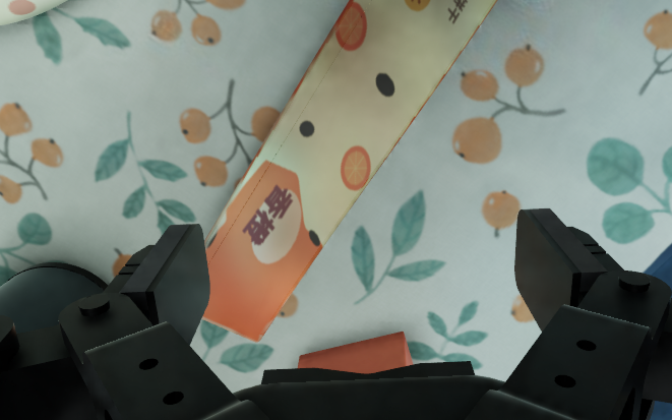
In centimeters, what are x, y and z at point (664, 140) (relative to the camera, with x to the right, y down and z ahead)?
(19.2, -4.0, 33.4)

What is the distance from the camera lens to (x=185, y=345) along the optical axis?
84 millimetres

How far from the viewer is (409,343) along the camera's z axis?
38.7 centimetres

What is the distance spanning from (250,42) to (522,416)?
291 mm

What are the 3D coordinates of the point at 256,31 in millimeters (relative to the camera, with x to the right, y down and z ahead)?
(-43, -98, 319)

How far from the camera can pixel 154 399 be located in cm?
7.3

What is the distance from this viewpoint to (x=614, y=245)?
14.14 inches

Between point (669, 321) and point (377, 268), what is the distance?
0.891ft

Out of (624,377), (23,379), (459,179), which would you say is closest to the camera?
(624,377)

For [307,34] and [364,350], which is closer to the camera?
[307,34]

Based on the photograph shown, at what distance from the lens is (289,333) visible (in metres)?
0.387

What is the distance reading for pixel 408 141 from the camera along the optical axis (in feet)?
1.108

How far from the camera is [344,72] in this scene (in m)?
0.245

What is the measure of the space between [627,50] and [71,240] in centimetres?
34.6

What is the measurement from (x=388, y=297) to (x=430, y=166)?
0.298ft

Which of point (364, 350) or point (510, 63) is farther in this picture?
point (364, 350)

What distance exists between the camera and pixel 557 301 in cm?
11.9

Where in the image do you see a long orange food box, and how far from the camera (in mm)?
[372,88], 247 mm
